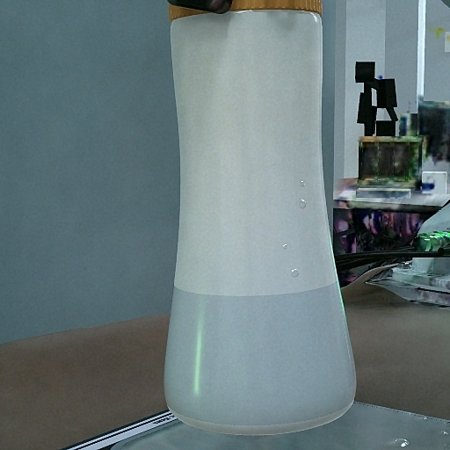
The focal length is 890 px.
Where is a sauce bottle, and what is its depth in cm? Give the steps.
Location: (234, 257)
Endpoints: (260, 9), (260, 435)
Span in pixels = 435 - 9 = 426 px
Real span: about 13.7 cm
Distance from the camera = focal length * real span / span in pixels = 890 * 13.7 / 426 = 28.6 cm
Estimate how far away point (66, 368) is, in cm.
64.6
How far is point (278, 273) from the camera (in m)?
0.292
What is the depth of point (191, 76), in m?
0.294
